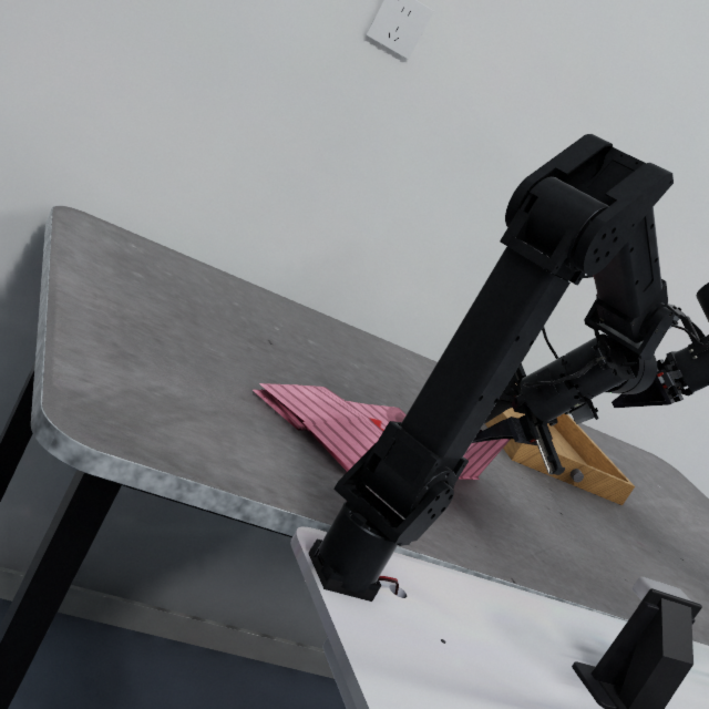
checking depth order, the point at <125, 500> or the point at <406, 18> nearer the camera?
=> the point at <406, 18>
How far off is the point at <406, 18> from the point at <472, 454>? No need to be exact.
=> 0.7 m
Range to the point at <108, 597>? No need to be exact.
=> 1.8 m
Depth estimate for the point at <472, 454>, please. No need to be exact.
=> 1.2 m
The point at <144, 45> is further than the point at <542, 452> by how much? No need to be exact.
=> 0.4 m
